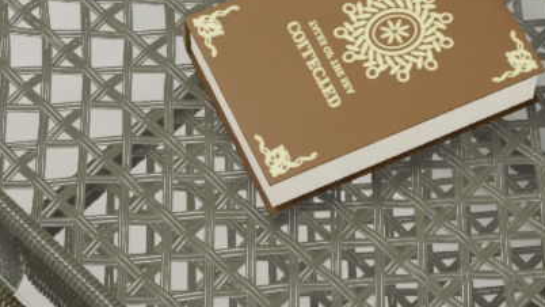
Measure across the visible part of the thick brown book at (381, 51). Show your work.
True size ≈ 22.1 cm
Edge pixels: (221, 119), (502, 0)
Size in pixels = √((502 - 221)² + (119 - 0)²) = 305 px
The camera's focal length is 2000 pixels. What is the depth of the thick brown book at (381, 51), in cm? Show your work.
Distance = focal length × true size / size in pixels = 2000 × 22.1 / 305 = 144.9 cm
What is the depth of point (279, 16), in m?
1.441
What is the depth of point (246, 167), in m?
1.419
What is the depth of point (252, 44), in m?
1.427
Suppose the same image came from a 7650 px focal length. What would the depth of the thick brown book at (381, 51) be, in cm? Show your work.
Distance = focal length × true size / size in pixels = 7650 × 22.1 / 305 = 554.3 cm
